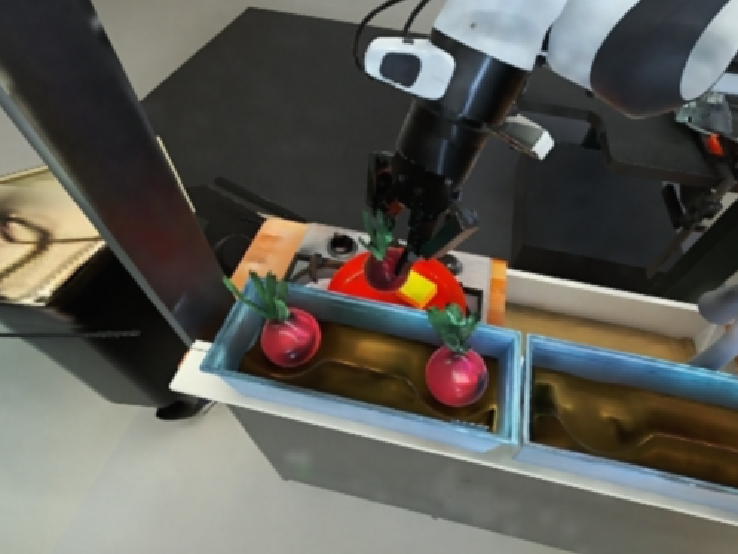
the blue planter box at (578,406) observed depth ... 373 mm
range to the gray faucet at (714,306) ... 413 mm
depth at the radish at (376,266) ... 441 mm
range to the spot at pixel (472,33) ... 287 mm
